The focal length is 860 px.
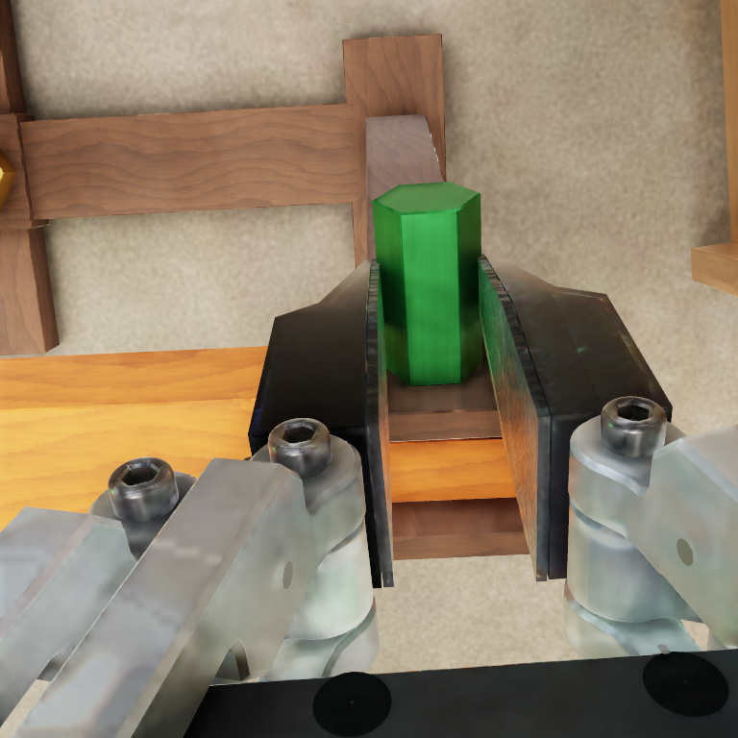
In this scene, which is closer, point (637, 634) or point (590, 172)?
point (637, 634)

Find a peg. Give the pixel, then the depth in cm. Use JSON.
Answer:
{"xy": [439, 222], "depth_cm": 12.0}

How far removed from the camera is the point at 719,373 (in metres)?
0.355

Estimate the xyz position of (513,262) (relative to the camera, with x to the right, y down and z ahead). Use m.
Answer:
(0.058, -0.043, 0.345)

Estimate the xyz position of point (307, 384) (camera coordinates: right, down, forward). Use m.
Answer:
(-0.006, 0.002, 0.088)

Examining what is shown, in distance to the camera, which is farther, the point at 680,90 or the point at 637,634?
the point at 680,90

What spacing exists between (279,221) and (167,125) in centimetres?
5.5

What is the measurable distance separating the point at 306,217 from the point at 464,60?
0.085 m

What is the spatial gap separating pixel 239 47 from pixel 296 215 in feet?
0.217

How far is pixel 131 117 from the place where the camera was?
1.039ft

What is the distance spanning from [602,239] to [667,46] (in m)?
0.075

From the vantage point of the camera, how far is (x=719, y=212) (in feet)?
1.113

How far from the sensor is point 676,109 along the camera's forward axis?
0.330 metres

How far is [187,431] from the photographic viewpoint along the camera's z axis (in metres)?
0.134

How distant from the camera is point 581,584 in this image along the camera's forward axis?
0.077 metres

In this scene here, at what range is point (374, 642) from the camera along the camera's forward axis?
8.2 cm

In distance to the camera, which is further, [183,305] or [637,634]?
[183,305]

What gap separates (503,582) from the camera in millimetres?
379
